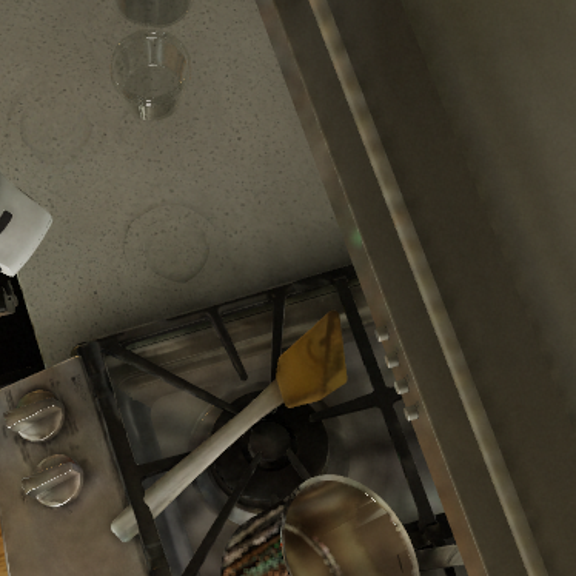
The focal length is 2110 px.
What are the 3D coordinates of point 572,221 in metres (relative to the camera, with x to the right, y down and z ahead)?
(0.163, -0.038, 1.218)

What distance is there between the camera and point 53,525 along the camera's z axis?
202.2cm

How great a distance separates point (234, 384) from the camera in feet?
6.97

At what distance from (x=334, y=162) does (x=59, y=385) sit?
2.735ft

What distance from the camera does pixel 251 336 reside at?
2120 millimetres

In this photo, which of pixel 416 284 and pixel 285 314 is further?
pixel 285 314

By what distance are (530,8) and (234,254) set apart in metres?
0.94

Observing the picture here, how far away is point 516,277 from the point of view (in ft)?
4.12

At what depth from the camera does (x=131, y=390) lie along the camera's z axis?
2.11 meters

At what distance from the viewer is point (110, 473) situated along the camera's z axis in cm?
201.9

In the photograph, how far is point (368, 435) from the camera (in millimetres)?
2108

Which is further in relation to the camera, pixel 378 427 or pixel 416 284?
pixel 378 427

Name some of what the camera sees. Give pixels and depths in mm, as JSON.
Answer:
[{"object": "steel saucepan", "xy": [327, 535], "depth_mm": 1989}, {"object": "yellow spatula", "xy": [299, 378], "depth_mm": 2041}, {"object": "range knob", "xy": [59, 485], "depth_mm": 2015}, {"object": "small clear glass container", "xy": [165, 77], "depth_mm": 2224}]

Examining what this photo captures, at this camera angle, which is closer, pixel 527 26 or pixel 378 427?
pixel 527 26

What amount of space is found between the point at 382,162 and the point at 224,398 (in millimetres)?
897

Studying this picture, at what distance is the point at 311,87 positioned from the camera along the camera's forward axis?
4.290 feet

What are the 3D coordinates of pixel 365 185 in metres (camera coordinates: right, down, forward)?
(0.047, -0.062, 1.281)

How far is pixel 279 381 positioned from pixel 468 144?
0.78 meters
